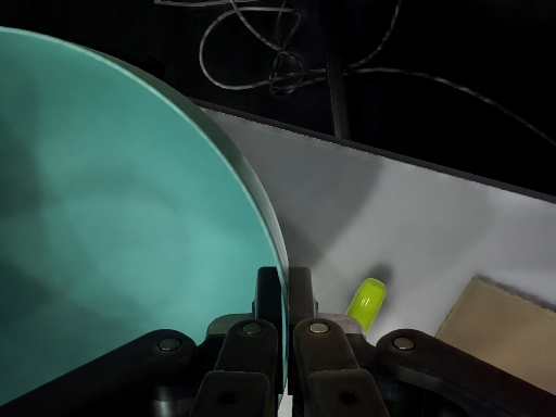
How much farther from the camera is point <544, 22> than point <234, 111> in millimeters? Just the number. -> 597
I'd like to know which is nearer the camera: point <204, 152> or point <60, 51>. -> point <60, 51>
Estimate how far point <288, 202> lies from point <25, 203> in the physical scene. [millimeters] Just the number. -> 113
